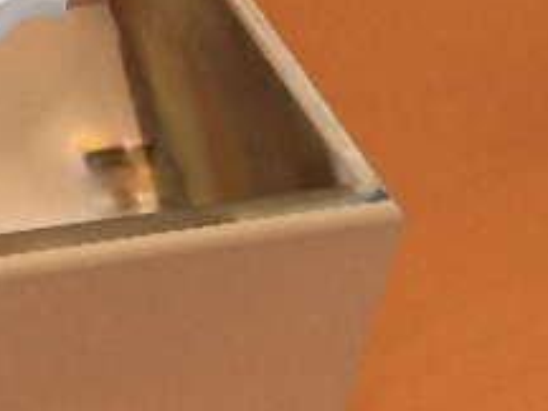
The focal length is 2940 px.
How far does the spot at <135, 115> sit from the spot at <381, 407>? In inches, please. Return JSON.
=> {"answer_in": 3.3}
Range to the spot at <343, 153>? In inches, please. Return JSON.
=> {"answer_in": 20.9}
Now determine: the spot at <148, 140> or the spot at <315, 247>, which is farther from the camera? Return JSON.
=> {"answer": "spot at <148, 140>"}
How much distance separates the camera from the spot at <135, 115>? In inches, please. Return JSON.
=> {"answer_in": 25.2}
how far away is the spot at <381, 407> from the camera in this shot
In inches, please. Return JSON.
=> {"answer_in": 24.8}
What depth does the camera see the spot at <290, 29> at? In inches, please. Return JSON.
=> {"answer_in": 26.6}
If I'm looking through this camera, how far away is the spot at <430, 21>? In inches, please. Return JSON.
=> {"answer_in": 26.9}
